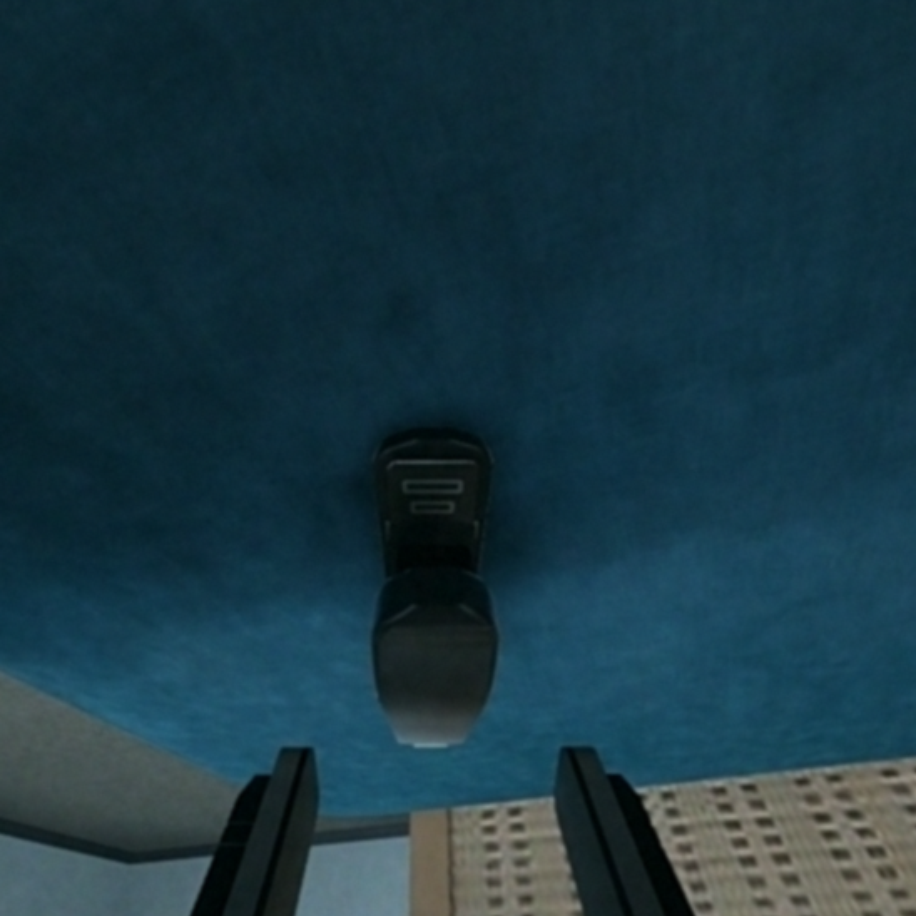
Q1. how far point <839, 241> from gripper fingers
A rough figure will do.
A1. The straight-line distance between the gripper tips and point <839, 241> is 14 cm.

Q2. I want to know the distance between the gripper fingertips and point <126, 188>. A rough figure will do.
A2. Right now, point <126, 188> is 14 cm from the gripper tips.

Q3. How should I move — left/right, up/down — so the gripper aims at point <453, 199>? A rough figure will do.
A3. You point straight at point <453, 199> after moving 0 cm to the right and 12 cm up.

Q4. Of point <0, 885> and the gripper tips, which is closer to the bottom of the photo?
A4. Point <0, 885> is nearer the bottom of the photo than the gripper tips.

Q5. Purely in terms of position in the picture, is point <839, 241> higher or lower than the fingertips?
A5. Point <839, 241> is higher in the picture.

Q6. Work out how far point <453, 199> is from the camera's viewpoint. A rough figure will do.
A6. Point <453, 199> appears at a camera distance of 9 cm.

